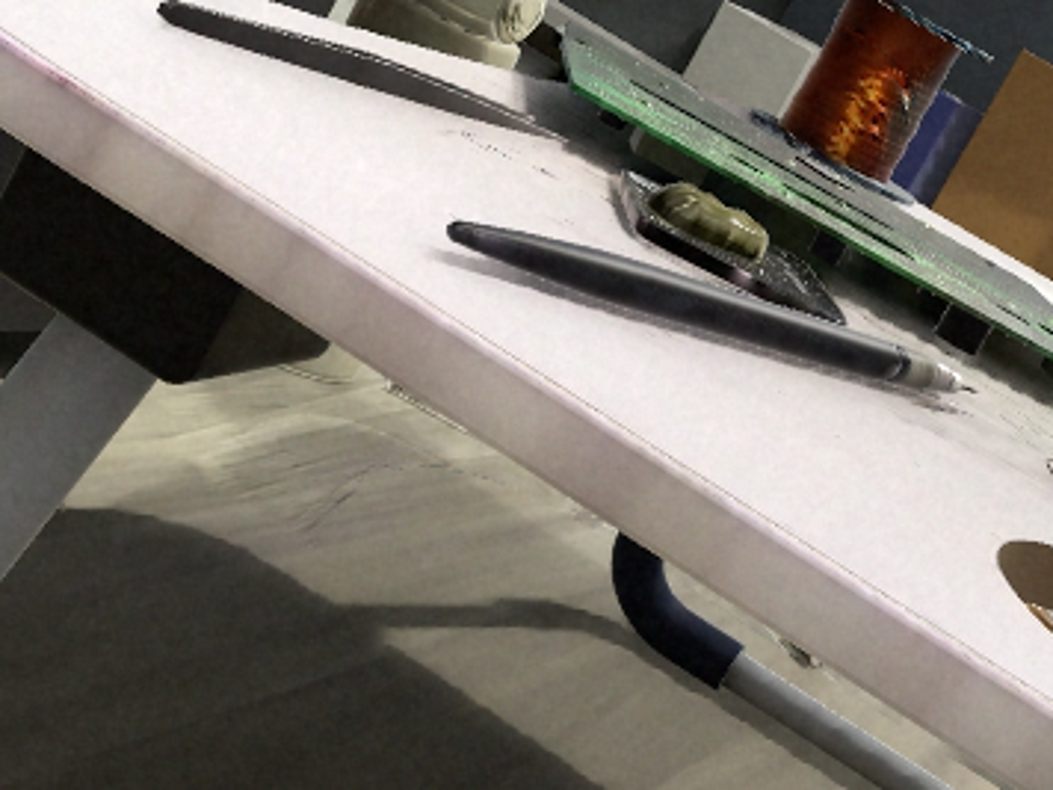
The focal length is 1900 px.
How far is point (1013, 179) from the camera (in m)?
2.47
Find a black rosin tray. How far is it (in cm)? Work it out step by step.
Pixel: (714, 252)
Opposite edges: (618, 188), (827, 293)
Apparent size = sqrt((827 - 618)^2 + (293 - 188)^2) = 234 px
Physical size: about 5.0 cm
Distance from the camera = focal length * physical size / apparent size = 1900 * 5.0 / 234 = 40.6 cm
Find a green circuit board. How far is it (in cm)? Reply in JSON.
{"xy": [735, 152], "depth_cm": 48.6}
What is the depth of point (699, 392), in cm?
28.2
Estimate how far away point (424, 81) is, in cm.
38.2
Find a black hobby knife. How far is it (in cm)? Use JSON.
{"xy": [844, 347], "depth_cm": 34.5}
